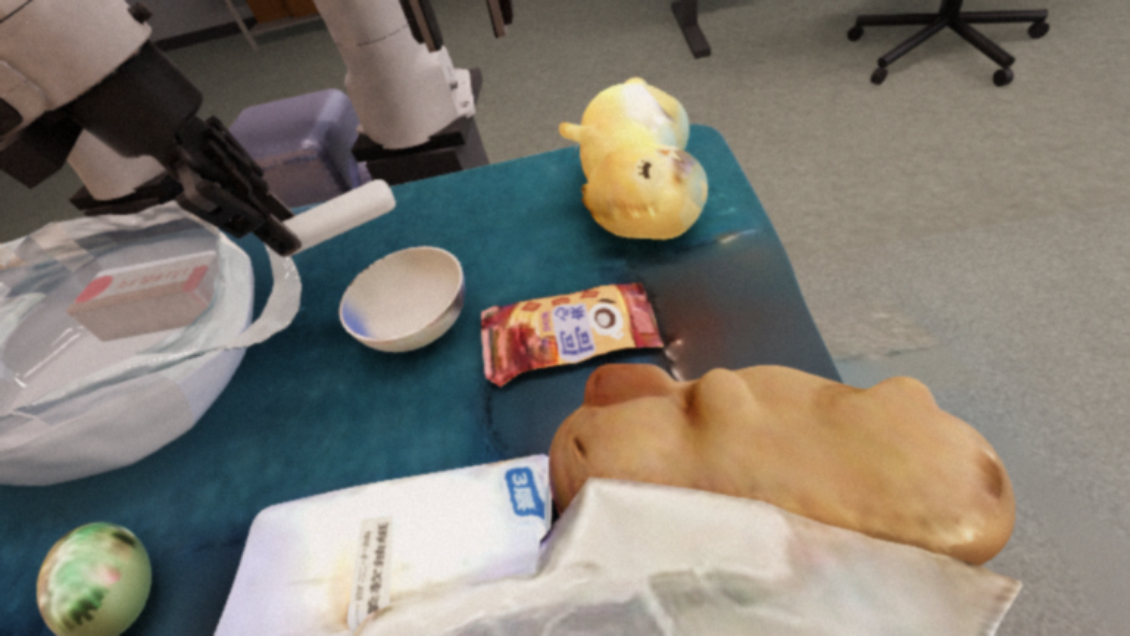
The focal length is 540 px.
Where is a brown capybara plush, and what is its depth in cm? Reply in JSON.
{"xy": [936, 458], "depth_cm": 27.9}
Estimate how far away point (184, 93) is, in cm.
38.5
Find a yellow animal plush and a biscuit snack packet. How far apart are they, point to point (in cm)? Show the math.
Yellow animal plush: pixel (621, 172), depth ≈ 51.7 cm
Biscuit snack packet: pixel (621, 308), depth ≈ 49.4 cm
Offset in the image plane ≈ 13.0 cm
Depth offset = 51.7 - 49.4 = 2.3 cm
Straight-line distance = √(offset in the image plane² + depth offset²) = √(13.0² + 2.3²) = 13.2 cm
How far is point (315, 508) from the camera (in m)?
0.366
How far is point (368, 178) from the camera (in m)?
0.947
